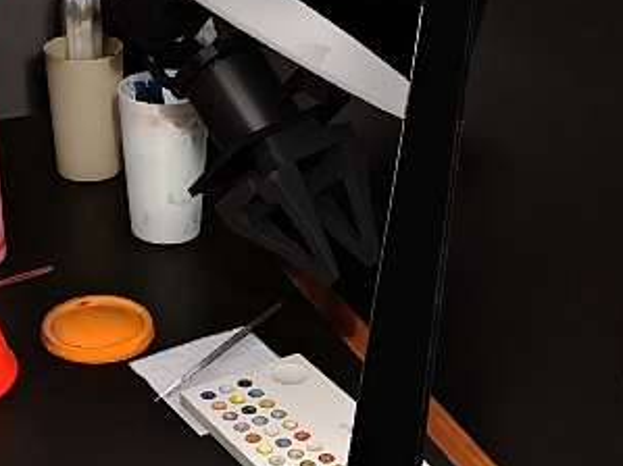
1. the depth at the spot at (526, 394)? No need to be exact.
7 feet
2. What depth does the camera see the white color palette at (246, 419) at? No need to be exact.
3 feet
3. The spot at (148, 130) — depth? No need to be exact.
4 feet
4. What's the depth to the spot at (288, 161)? No need to be exact.
3 feet
